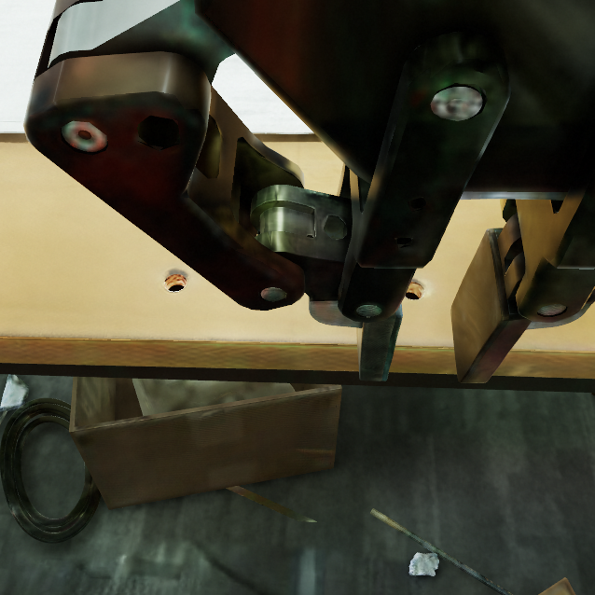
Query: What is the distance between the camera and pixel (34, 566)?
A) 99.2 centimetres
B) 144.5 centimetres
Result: A
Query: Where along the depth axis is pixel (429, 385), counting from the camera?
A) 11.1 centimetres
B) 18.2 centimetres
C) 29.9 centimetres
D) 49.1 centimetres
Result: C
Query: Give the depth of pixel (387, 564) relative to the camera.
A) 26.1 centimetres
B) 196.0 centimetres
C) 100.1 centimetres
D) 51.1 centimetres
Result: C
